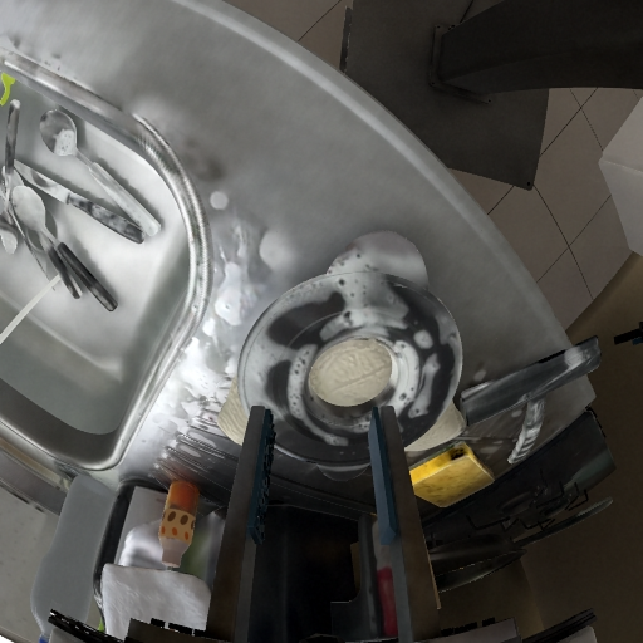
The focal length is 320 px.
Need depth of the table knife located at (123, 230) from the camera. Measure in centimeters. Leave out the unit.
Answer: 25.9
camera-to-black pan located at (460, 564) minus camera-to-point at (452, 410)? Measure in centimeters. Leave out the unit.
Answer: 10.2
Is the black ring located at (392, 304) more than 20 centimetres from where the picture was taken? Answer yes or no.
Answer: no
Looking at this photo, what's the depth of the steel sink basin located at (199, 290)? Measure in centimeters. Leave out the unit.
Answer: 16.6
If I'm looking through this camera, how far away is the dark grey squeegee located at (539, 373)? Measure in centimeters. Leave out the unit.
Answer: 21.3
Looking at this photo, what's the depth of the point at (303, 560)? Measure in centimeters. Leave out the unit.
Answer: 23.3
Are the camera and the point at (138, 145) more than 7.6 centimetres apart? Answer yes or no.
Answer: yes
